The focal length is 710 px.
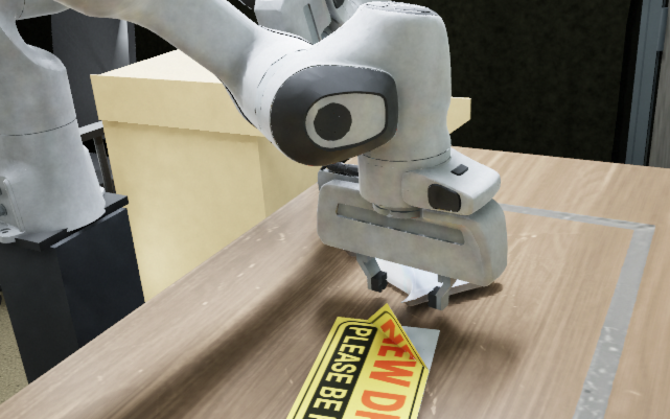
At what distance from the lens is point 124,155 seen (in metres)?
1.915

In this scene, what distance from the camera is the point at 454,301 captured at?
0.755m

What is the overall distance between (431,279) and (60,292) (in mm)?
529

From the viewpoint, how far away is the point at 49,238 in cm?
94.3

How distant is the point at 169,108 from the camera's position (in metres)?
1.762

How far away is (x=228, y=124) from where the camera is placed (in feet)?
5.569

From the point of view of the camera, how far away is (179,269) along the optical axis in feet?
6.526

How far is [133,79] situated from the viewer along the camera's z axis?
70.18 inches

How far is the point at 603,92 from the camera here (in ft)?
7.115

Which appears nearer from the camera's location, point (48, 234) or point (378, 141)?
point (378, 141)

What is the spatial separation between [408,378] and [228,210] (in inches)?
48.88

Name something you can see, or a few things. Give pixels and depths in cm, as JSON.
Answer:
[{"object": "bumper sticker", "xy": [353, 390], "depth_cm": 62.2}]

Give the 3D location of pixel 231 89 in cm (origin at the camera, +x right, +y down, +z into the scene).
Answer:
(-9.9, -11.5, 67.8)

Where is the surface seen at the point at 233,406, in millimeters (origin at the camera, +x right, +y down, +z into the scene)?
(-88, 172, 617)

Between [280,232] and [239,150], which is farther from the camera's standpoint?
[239,150]

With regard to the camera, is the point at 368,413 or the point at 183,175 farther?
the point at 183,175

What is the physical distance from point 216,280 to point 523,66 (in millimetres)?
1688

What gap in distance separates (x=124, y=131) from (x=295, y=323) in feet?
4.264
